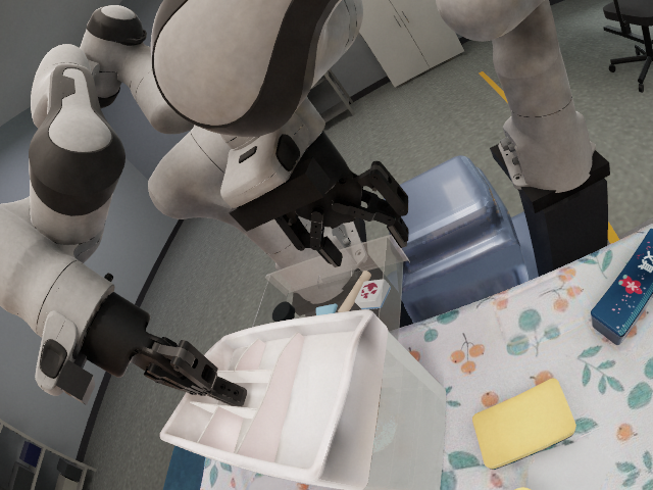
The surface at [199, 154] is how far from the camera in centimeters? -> The camera is separated from the surface at [199, 154] by 45.2 cm.
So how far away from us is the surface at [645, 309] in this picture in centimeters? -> From where the picture was taken, the surface at [645, 309] is about 27.6 cm away.
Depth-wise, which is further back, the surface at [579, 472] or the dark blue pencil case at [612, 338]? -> Looking at the surface at [579, 472] and the dark blue pencil case at [612, 338], the one further back is the dark blue pencil case at [612, 338].
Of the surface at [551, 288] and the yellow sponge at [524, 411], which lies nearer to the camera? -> Weighing the surface at [551, 288] against the yellow sponge at [524, 411] for camera distance, the nearer is the yellow sponge at [524, 411].
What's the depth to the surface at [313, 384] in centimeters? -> The z-distance from the camera to the surface at [313, 384] is 29.2 cm.
